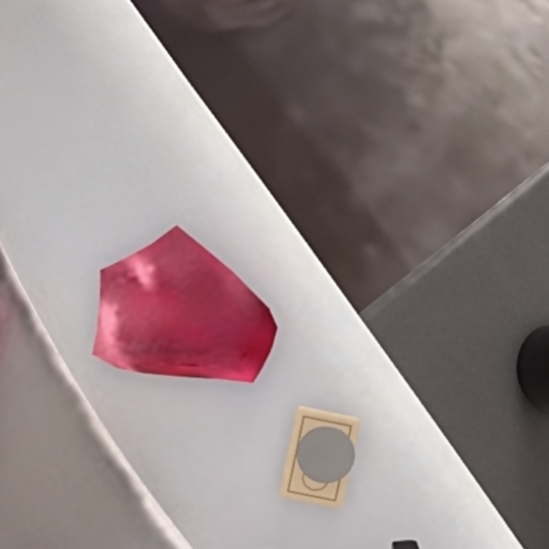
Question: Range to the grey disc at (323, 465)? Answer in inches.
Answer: 7.5 inches

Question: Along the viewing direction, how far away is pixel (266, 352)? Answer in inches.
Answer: 8.0 inches

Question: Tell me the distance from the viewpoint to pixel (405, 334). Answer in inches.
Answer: 26.4 inches

